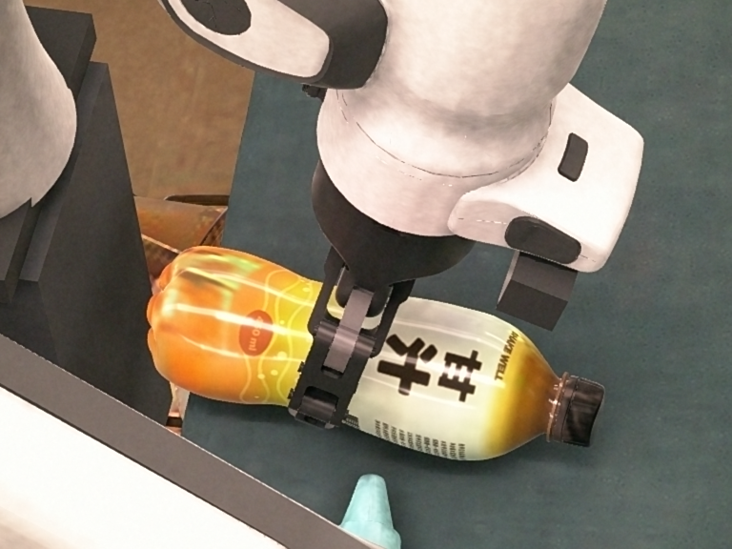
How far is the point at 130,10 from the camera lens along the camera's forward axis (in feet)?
7.730

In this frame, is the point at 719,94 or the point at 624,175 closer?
the point at 624,175

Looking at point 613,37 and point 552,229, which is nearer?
point 552,229

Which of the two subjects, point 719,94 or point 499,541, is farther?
point 719,94

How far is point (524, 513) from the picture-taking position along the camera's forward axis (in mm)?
1244

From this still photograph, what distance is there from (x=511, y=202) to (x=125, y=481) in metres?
0.529

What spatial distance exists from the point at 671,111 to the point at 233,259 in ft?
0.853

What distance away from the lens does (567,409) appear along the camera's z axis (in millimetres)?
1219

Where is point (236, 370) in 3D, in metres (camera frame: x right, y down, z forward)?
(-0.059, 0.044, 1.234)

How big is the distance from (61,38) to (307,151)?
0.469 feet

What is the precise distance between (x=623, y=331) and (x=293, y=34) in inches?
14.13

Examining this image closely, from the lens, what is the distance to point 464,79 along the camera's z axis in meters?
0.992

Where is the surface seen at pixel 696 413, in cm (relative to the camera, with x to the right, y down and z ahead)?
(15.5, 6.5, 127.0)

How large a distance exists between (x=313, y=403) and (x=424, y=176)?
0.499 ft

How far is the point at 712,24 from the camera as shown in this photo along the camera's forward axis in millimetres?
1403

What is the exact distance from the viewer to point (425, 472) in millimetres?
1258

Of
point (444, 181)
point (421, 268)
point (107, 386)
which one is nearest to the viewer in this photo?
point (444, 181)

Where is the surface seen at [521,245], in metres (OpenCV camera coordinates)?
(0.063, -0.012, 1.084)

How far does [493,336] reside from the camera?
1.219 m

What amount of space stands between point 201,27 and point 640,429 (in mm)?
357

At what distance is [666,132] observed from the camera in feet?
4.476

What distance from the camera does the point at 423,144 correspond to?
3.397 feet

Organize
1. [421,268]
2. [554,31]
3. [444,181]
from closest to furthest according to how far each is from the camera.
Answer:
[554,31], [444,181], [421,268]
